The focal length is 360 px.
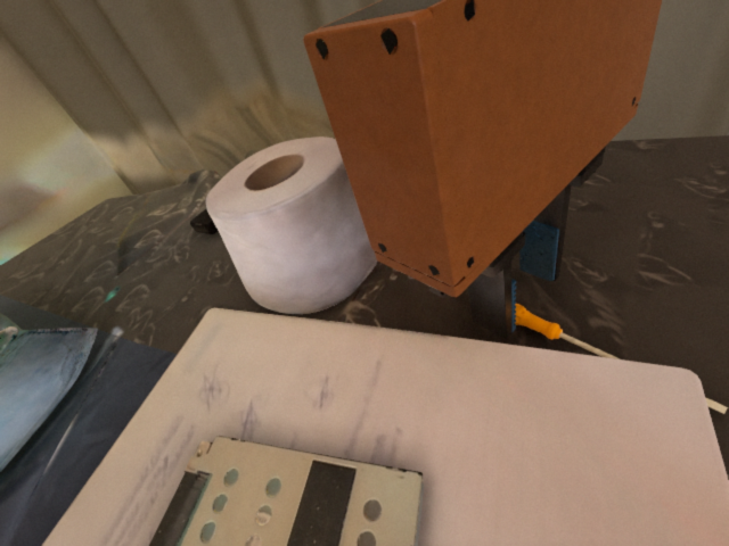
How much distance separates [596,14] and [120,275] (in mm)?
490

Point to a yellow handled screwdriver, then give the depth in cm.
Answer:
[551,329], 21.2 cm

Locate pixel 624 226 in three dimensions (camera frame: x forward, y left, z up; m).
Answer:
(0.271, -0.197, 0.035)

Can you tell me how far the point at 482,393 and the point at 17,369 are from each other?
12.37 inches

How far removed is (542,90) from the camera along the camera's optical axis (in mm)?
118

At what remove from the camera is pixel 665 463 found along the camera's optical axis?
130mm

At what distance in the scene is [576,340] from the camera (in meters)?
0.205

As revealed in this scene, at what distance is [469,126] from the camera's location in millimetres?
99

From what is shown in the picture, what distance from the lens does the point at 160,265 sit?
420mm

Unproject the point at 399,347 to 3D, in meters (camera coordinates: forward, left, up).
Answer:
(0.196, -0.019, -0.041)

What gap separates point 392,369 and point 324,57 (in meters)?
0.143

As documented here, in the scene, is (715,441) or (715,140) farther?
(715,140)

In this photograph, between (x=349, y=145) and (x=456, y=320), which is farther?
(x=456, y=320)

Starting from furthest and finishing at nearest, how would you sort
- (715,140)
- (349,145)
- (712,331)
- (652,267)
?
1. (715,140)
2. (652,267)
3. (712,331)
4. (349,145)

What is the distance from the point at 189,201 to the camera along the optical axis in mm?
541

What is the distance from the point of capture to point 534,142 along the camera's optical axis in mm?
127

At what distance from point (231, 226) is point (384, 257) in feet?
0.432

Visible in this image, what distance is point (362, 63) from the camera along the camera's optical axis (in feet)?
0.302
